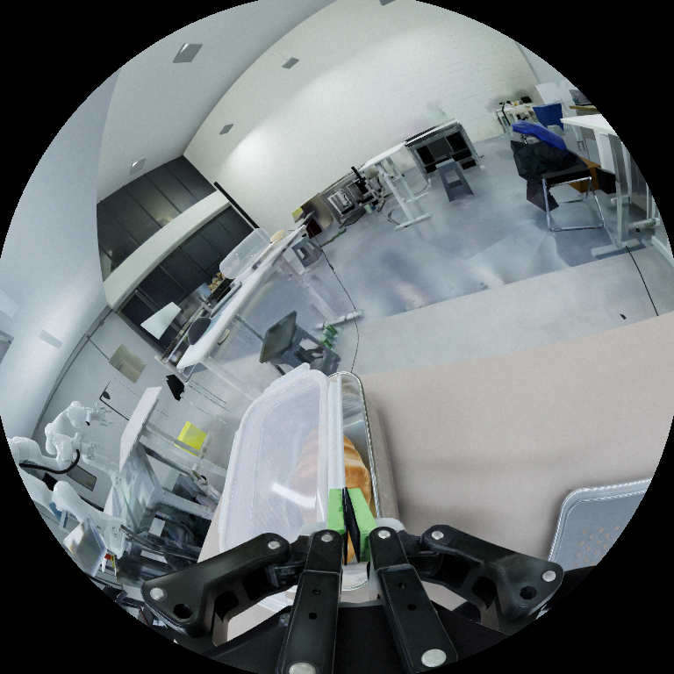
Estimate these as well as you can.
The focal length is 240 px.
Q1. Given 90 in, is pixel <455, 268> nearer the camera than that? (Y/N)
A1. Y

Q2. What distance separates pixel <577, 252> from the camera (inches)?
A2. 35.5 in

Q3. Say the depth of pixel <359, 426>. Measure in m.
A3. 0.238 m

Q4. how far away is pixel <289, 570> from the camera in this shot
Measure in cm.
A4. 5.6 cm

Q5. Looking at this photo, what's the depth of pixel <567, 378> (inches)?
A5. 5.1 in

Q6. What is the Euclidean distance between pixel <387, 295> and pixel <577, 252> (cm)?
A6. 154.5 cm

